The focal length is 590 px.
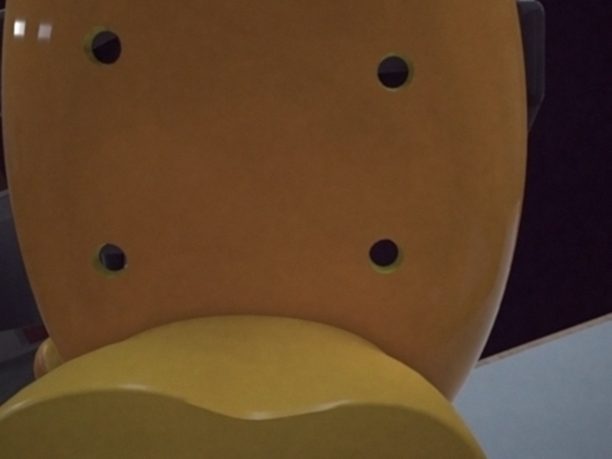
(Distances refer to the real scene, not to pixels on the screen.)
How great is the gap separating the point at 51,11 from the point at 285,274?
3.8 cm

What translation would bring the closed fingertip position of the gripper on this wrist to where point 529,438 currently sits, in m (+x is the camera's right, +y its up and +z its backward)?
(0.132, -0.114, -0.272)

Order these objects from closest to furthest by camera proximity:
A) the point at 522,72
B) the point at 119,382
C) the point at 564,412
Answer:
the point at 119,382
the point at 522,72
the point at 564,412

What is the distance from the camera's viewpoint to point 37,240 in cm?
6.9

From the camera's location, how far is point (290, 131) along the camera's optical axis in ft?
0.214

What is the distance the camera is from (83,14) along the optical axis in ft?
0.205

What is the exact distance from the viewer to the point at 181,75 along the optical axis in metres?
0.064

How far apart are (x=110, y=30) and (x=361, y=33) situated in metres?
0.027

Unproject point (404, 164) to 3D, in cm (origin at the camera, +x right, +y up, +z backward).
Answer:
(1.1, 0.7, -6.6)

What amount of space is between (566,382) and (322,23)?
38.9 cm

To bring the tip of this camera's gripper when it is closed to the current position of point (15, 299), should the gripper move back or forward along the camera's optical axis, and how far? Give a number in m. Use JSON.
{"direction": "forward", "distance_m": 0.373}

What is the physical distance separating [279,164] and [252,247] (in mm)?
10

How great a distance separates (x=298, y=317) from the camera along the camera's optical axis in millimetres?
70

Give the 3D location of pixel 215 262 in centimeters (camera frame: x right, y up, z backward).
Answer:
(-1.1, -0.4, -6.8)

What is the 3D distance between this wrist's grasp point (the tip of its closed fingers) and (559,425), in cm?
33.0

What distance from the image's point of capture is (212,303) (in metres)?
0.069

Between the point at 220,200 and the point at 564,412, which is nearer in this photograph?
the point at 220,200

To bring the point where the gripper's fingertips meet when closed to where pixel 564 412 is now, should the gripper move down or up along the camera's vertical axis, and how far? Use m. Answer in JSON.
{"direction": "down", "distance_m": 0.102}

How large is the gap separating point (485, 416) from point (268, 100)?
14.64 inches

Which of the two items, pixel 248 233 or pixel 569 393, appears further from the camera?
pixel 569 393

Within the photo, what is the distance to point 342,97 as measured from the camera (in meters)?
0.064

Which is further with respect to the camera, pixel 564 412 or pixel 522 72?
pixel 564 412

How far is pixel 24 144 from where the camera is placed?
0.067 meters

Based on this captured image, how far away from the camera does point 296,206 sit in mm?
67

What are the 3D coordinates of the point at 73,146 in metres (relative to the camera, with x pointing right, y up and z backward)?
(-0.026, 0.009, -0.065)

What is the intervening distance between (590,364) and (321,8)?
1.323 feet

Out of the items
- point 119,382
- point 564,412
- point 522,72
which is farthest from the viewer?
point 564,412
